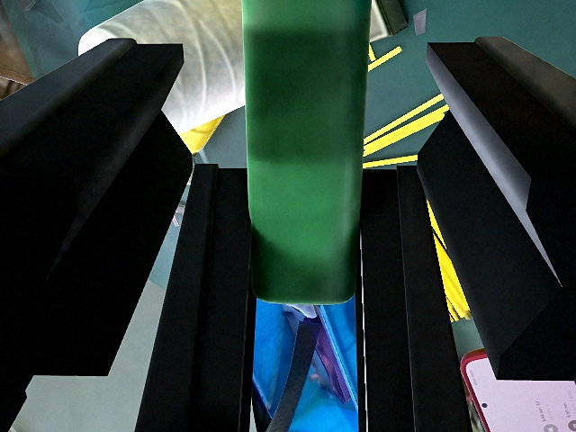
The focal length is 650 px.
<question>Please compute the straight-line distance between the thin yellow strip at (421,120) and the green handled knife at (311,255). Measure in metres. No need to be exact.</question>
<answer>About 0.41 meters.</answer>
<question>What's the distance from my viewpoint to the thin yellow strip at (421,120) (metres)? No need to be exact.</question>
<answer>I'd estimate 0.51 meters.</answer>
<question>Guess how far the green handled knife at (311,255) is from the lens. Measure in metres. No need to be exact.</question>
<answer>Approximately 0.13 meters.</answer>
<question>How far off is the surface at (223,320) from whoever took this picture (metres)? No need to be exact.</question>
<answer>Roughly 0.12 meters from the viewpoint.</answer>
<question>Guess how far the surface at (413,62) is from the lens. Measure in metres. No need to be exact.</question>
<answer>0.49 meters or so.</answer>
